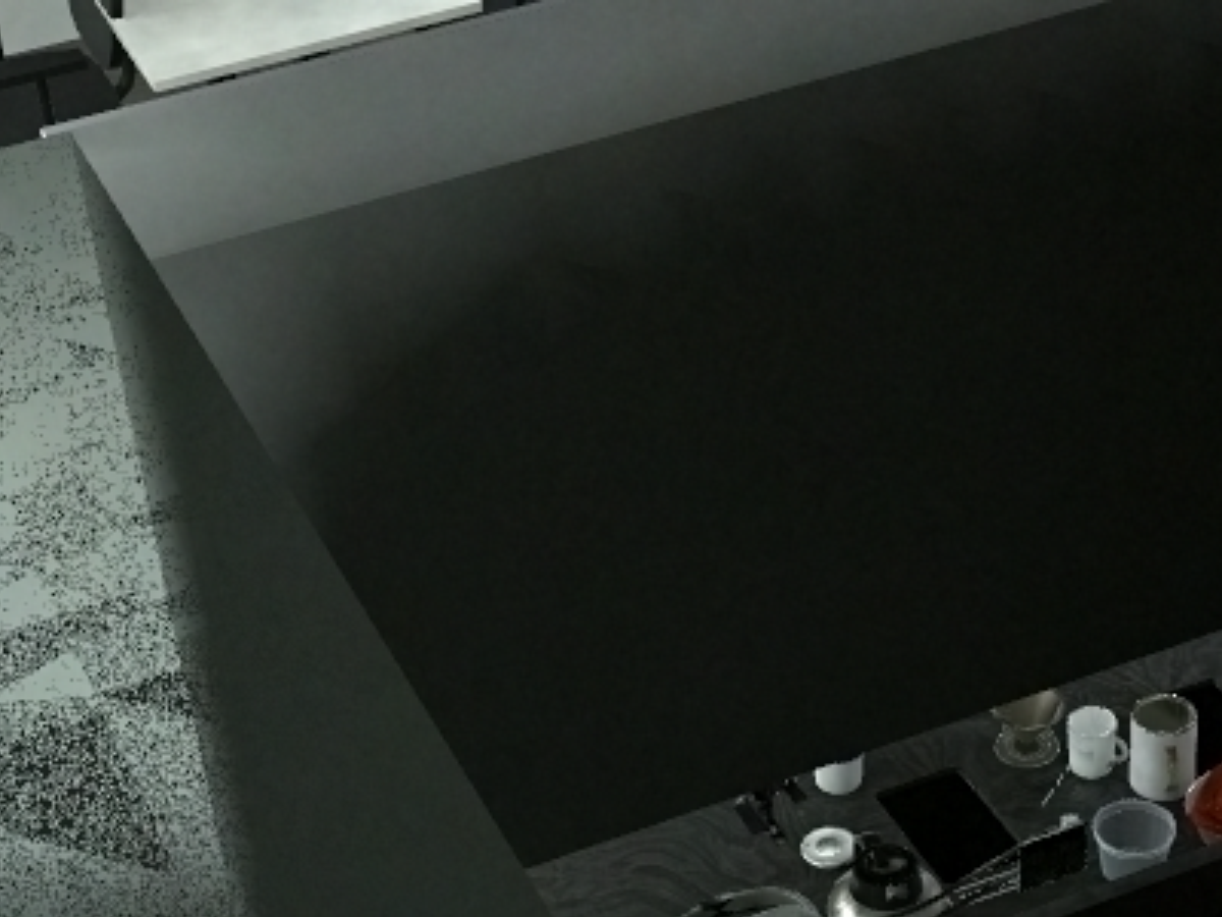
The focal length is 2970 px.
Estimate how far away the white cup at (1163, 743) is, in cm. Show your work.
True span ≈ 15.3 cm
Edges: (1163, 694), (1163, 800)
Apparent span = 800 - 694 = 106 px
Depth = focal length · true span / apparent span = 2970 · 15.3 / 106 = 428.7 cm
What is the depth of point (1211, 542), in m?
3.731
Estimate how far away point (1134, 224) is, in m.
3.401
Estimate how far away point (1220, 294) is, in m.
3.513
